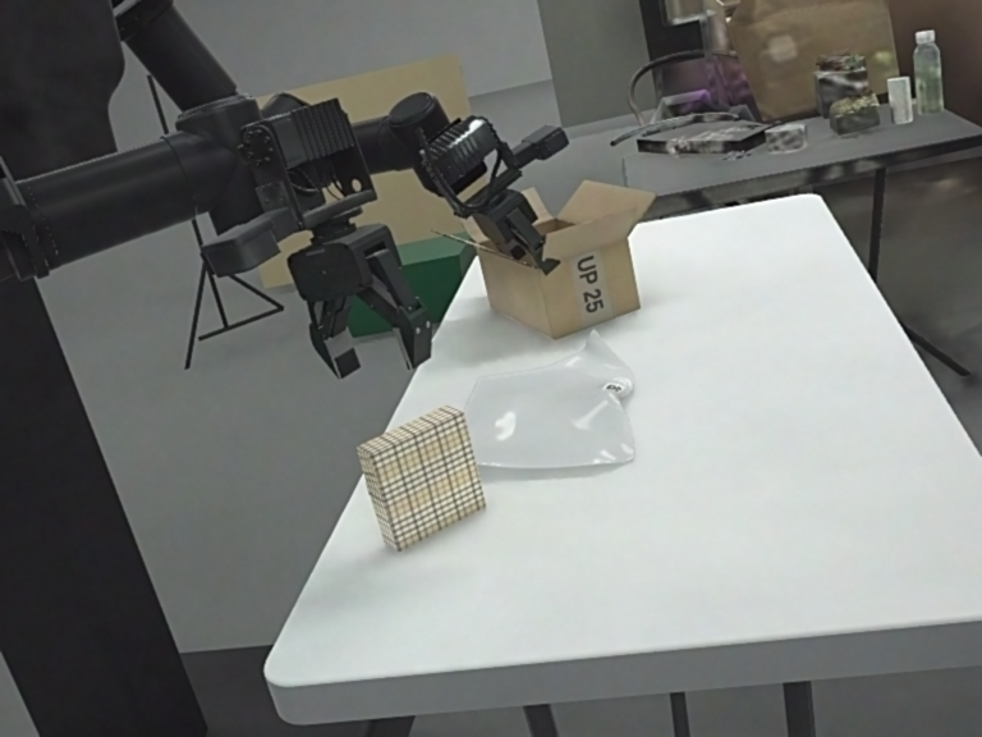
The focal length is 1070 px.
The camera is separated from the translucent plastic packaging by 4 feet.
